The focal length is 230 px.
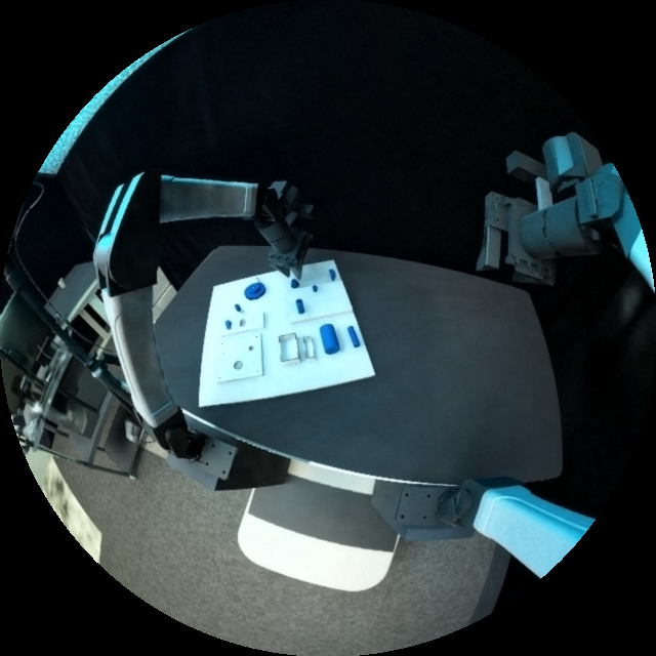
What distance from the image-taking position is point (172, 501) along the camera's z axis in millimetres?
882

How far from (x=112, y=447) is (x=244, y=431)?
1703 millimetres

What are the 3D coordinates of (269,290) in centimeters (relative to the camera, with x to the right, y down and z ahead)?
(-16.3, -10.3, 60.7)

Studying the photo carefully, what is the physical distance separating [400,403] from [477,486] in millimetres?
230

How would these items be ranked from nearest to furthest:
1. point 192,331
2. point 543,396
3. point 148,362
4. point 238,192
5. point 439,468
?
point 148,362
point 238,192
point 439,468
point 543,396
point 192,331

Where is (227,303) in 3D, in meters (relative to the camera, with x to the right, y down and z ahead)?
(-0.283, -0.067, 0.590)

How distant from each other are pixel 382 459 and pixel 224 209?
47.9 centimetres

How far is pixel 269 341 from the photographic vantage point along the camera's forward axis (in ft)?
1.660

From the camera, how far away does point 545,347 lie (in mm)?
434

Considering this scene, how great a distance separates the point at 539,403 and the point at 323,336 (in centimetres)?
55.4

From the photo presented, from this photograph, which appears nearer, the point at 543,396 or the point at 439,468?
the point at 439,468

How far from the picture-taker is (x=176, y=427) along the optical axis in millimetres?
268

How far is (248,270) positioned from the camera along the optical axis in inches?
26.87

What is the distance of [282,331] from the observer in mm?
521

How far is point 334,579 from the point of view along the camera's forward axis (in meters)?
0.499

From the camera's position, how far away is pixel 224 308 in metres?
0.582

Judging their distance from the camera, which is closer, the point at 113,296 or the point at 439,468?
the point at 113,296

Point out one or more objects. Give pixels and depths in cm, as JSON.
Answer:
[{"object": "large blue cylinder", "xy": [327, 333], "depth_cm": 46.9}, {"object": "cart", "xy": [123, 426], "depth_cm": 107.7}, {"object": "white task board", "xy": [260, 362], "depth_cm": 46.5}]
